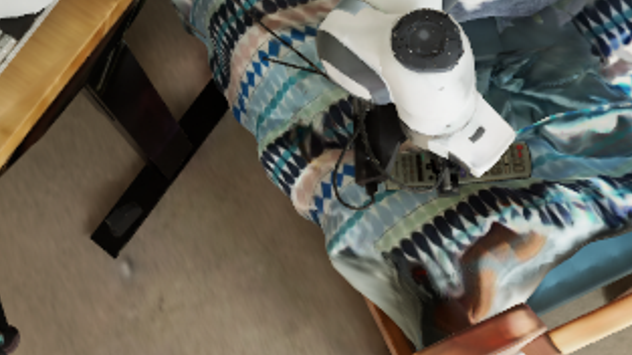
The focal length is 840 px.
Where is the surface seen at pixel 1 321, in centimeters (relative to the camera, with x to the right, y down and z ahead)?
(-35.0, 16.1, 92.0)

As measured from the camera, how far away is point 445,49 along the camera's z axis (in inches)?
32.09

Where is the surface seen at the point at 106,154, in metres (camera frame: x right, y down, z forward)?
(-0.520, -0.058, 2.064)

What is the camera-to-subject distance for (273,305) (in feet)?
6.30

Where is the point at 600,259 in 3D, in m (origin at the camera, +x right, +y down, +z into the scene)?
(0.446, 0.128, 1.350)

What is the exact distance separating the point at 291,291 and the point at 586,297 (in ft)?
2.13

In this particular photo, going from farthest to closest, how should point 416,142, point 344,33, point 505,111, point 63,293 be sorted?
1. point 63,293
2. point 505,111
3. point 416,142
4. point 344,33

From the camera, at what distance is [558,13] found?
4.605 feet

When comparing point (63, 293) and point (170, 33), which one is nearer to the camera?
point (63, 293)

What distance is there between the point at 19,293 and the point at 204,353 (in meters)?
0.48

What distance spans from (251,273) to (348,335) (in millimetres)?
264

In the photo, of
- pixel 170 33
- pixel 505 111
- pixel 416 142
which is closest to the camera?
pixel 416 142

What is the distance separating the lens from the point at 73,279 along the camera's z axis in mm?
1972

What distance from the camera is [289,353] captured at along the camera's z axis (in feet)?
6.18

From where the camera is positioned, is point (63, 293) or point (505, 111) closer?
point (505, 111)

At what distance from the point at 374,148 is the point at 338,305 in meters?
0.99

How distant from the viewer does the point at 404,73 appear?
0.82 meters

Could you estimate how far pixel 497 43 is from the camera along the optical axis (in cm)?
138.4

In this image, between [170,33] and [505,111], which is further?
[170,33]

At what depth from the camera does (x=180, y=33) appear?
7.059 feet

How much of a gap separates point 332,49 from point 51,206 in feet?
4.40

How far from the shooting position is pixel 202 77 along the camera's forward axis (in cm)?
210.9

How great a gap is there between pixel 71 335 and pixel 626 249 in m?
1.23
